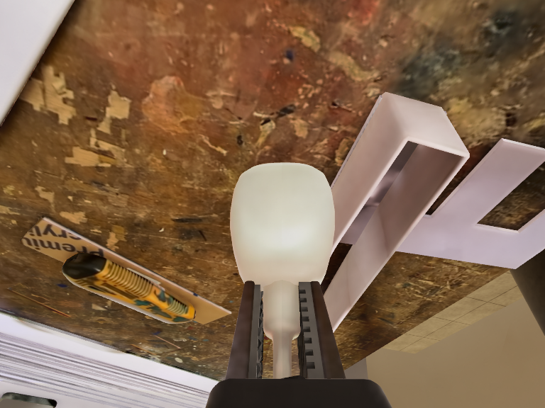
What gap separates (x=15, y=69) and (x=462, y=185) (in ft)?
0.947

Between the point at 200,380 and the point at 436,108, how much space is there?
55.4 centimetres

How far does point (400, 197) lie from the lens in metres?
0.234

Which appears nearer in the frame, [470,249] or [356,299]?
[356,299]

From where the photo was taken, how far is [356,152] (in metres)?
0.219

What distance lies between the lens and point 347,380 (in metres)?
0.046

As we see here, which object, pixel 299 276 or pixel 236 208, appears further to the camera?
pixel 236 208

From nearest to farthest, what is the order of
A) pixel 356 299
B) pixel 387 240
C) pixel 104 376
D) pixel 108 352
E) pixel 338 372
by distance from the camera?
pixel 338 372, pixel 387 240, pixel 356 299, pixel 108 352, pixel 104 376

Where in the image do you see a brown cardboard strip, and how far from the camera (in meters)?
(38, 239), 0.298 meters

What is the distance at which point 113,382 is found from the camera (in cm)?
54.8

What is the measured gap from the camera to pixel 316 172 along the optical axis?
15.4 cm

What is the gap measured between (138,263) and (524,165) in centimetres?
32.6

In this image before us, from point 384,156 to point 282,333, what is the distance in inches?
4.45

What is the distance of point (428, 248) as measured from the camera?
0.307 metres

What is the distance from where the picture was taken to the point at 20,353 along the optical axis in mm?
462

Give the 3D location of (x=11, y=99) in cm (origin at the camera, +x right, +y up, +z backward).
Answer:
(-15.0, 6.0, -19.9)

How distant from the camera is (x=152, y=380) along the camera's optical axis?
55.8 centimetres

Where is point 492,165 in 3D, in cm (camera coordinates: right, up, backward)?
(15.0, 2.6, -23.6)
